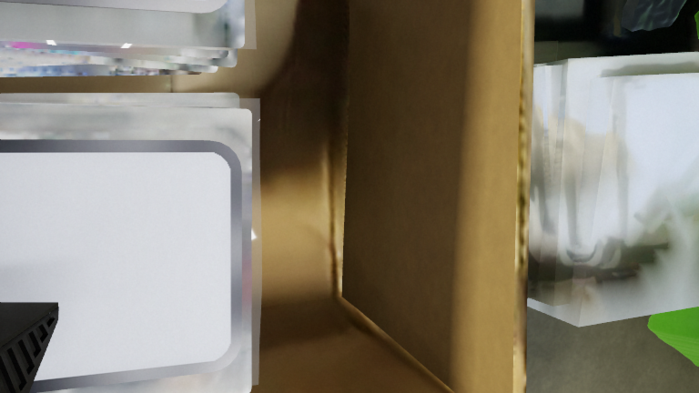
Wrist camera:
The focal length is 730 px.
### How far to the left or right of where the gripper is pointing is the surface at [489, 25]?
14.2 centimeters right

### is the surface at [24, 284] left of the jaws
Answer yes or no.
yes

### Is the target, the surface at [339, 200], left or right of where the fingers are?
right

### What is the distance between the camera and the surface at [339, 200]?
46.1 centimeters

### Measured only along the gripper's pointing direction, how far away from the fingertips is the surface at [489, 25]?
11.2 centimeters

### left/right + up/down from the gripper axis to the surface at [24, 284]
1.2 centimeters left; 5.4 centimeters down

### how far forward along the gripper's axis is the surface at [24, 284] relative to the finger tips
1.6 centimeters

